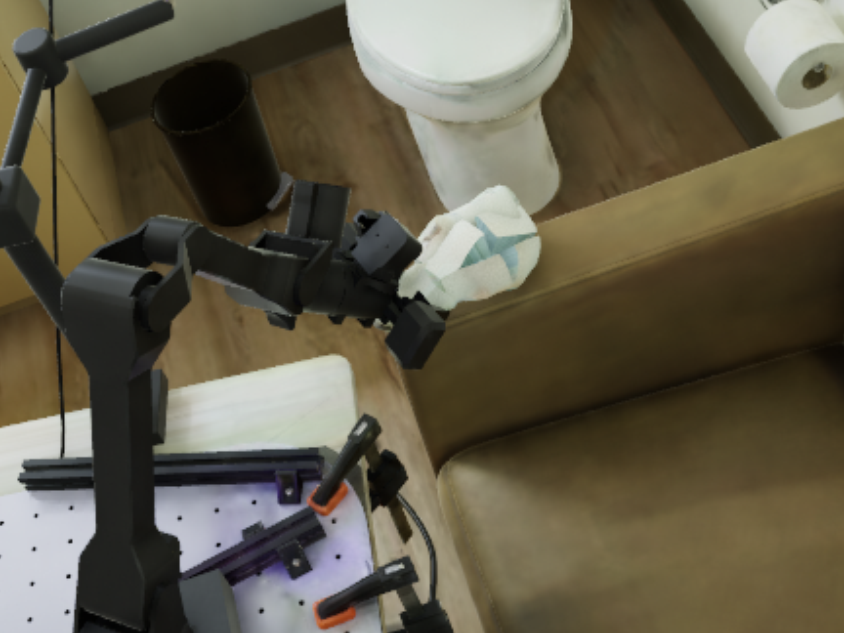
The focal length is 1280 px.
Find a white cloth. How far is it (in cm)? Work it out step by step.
Location: (456, 264)
Edges: (442, 215), (487, 298)
Span in pixels = sqrt((487 - 442)^2 + (298 - 215)^2) = 94 px
Physical span: about 10.3 cm
Distance = focal length * physical span / span in pixels = 1280 * 10.3 / 94 = 140.3 cm
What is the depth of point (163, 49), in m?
2.78
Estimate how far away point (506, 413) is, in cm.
157.8
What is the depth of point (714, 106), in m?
2.47
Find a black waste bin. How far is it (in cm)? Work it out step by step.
Location: (196, 127)
Edges: (186, 66), (261, 216)
Span in pixels = sqrt((261 - 186)^2 + (216 - 66)^2) = 168 px
Physical span: about 33.3 cm
Distance = focal length * physical span / span in pixels = 1280 * 33.3 / 168 = 253.7 cm
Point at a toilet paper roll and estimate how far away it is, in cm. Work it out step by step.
Location: (786, 69)
Edges: (770, 8), (831, 97)
Span in pixels = sqrt((831 - 770)^2 + (97 - 8)^2) = 108 px
Physical span: about 15.5 cm
Distance = focal length * physical span / span in pixels = 1280 * 15.5 / 108 = 183.7 cm
